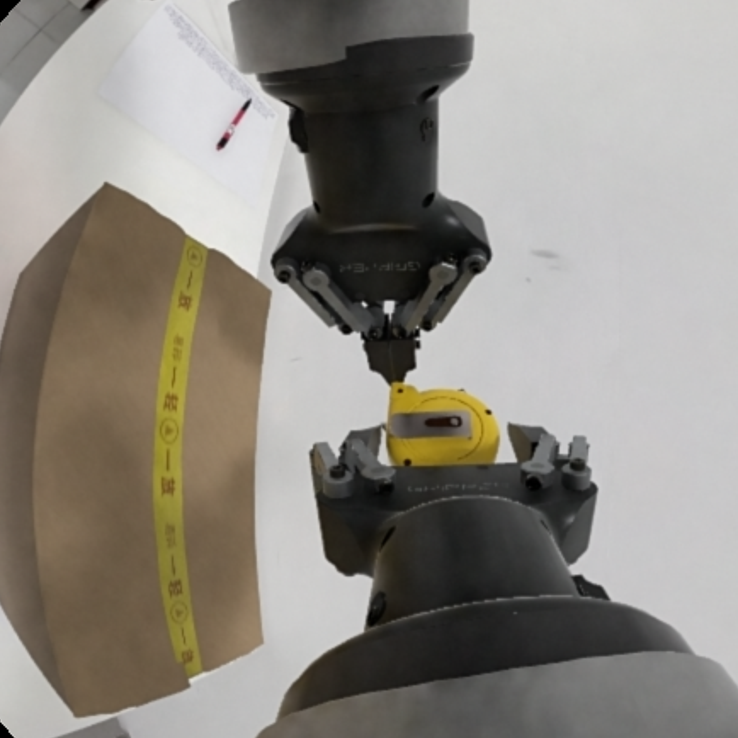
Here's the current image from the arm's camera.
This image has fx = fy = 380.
The brown cardboard box at pixel (162, 601) sits 160 mm from the camera.
Relative to the camera, pixel (250, 442) sits at a depth of 251 mm.
Measured from the camera, pixel (237, 510) is 229 mm away.
The brown cardboard box at pixel (162, 601) lies at a distance from pixel (572, 580) of about 200 mm.
Along the camera's viewing axis, pixel (424, 295) is 157 mm out.
From the lens, pixel (572, 580) is about 59 mm away.
